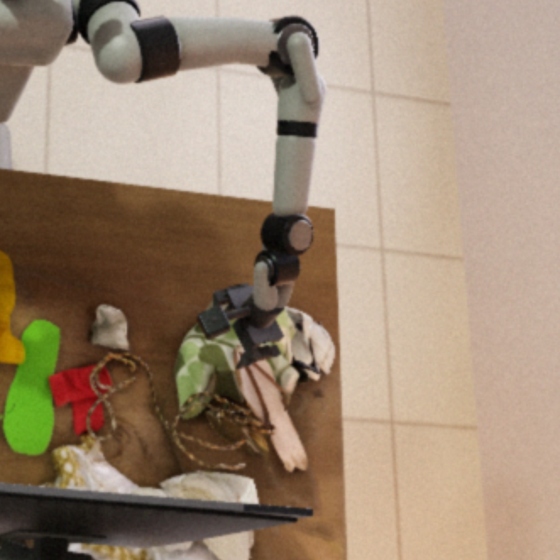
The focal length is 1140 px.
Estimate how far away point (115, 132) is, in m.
2.996
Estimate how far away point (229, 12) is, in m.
3.205
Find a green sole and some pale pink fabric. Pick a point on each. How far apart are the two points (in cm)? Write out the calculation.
Green sole: at (36, 371), depth ~ 196.9 cm
Pale pink fabric: at (256, 381), depth ~ 198.4 cm
Difference across the image ~ 38.3 cm
Depth difference = 198.4 - 196.9 = 1.5 cm
Straight-line distance = sqrt(difference across the image**2 + depth difference**2) = sqrt(38.3**2 + 1.5**2) = 38.3 cm
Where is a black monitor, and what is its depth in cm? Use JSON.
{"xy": [144, 516], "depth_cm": 131.8}
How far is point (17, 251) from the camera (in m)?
2.026
